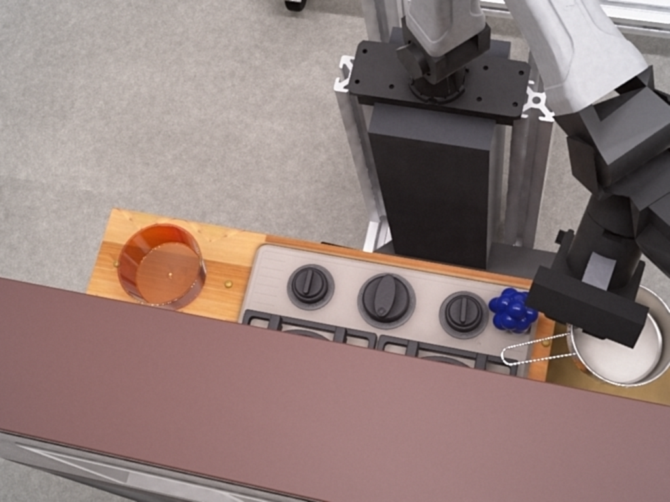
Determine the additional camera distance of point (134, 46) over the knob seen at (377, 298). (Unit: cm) 86.1 centimeters
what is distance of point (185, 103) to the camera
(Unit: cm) 187.4 centimeters
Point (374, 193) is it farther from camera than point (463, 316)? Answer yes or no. yes
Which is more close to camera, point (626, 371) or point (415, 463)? point (415, 463)
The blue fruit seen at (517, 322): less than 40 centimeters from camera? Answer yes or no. no
